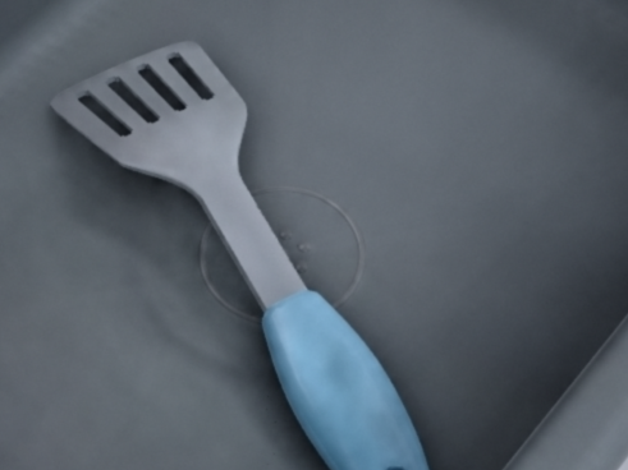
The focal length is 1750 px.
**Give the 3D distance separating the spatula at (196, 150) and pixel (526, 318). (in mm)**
75 millimetres

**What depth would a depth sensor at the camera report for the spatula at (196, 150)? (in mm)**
355 millimetres

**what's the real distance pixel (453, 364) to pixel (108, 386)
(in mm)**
68 millimetres

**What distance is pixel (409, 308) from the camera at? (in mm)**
355 millimetres

